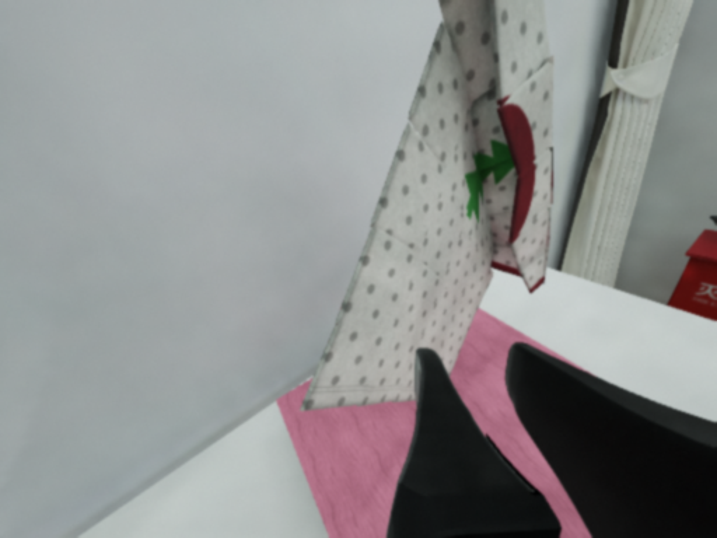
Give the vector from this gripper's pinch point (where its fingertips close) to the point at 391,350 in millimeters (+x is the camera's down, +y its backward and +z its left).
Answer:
(40, -158, 12)

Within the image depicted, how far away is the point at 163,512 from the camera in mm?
463

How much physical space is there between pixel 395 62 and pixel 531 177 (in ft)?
1.172

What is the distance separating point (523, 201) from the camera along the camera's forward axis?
0.320 m

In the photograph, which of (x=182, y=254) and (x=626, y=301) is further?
(x=626, y=301)

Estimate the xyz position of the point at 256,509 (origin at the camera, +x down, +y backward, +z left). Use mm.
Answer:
(366, -442, 155)

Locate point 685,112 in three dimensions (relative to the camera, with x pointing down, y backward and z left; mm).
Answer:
(-571, -1060, -1196)

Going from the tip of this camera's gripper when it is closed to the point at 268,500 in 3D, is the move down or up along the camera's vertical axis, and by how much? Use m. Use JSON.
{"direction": "down", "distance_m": 0.322}

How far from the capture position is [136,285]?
0.403m

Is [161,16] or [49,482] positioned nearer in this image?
[161,16]

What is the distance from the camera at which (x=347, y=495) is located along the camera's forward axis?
1.208 feet

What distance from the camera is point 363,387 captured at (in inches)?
9.92

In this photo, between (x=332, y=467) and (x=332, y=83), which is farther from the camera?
(x=332, y=83)

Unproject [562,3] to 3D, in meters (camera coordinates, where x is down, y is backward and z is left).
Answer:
(-0.654, -0.714, -0.502)

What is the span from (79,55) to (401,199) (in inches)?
14.78

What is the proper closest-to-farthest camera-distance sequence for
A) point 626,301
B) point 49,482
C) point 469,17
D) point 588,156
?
point 469,17
point 49,482
point 626,301
point 588,156

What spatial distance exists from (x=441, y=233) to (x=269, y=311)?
1.224ft

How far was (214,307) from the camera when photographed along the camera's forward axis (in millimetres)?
477

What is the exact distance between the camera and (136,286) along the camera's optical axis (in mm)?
403

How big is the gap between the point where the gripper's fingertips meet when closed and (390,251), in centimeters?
12.7

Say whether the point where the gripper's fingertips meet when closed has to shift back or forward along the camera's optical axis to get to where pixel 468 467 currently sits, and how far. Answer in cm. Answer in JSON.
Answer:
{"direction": "back", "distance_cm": 6.3}

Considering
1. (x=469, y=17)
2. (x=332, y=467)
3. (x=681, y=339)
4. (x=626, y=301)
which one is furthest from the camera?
(x=626, y=301)

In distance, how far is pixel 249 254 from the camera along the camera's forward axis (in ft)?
1.576

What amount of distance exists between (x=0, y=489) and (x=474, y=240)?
71.2 centimetres

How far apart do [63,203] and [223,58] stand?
259 millimetres

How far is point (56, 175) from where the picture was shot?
0.323 m

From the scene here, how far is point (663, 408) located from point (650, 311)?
0.761 m
